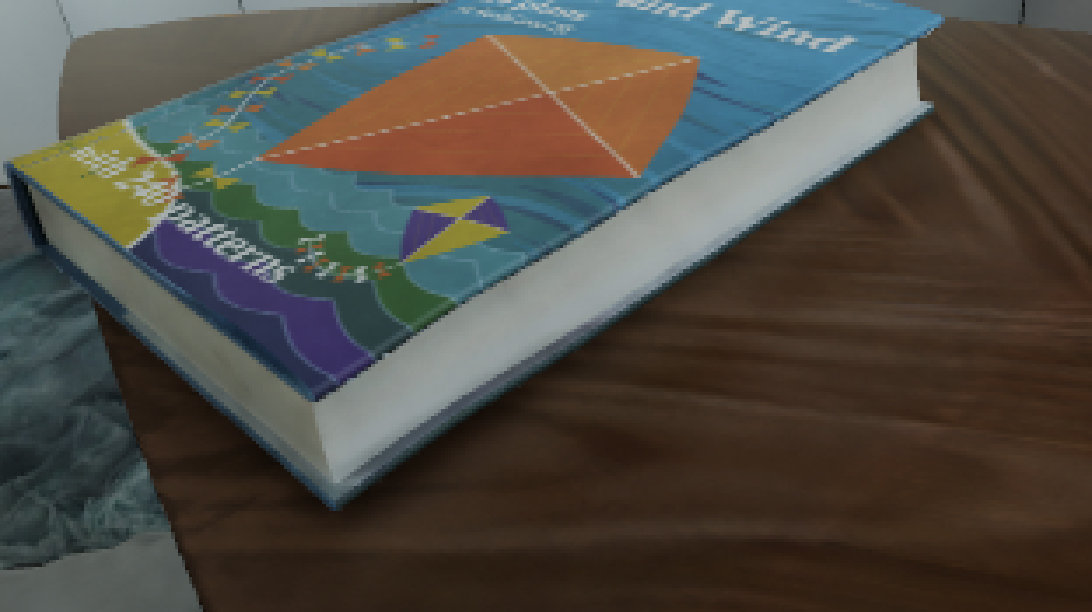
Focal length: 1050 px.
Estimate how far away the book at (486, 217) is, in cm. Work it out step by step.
Physical size ≈ 23.7 cm
Endpoints: (143, 345), (916, 58)
Size in pixels = √((916 − 143)² + (345 − 58)²) = 825 px
Distance = focal length × physical size ÷ size in pixels = 1050 × 23.7 ÷ 825 = 30.2 cm
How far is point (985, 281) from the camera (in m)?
0.254
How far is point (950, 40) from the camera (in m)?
0.389
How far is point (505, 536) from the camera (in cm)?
19.6
